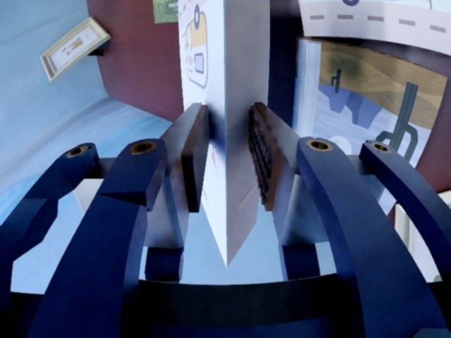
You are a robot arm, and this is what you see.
**How much lateral travel brings the tool tip in line with the point at (442,117) (cm)?**
right by 22.7 cm

**does the point at (199,39) fall within 3.2 cm of gripper tips**
no

**Q: how far are the fingertips from the point at (445,102) (cm)?**
approximately 22.9 cm

**How far is it, along the gripper's heading, from the fingertips to the point at (442,117) (cm)?**
approximately 3.6 cm

**What is the up/down distance the TCP must travel in the tool frame to align with the point at (442,117) (cm)?**
up by 1.5 cm

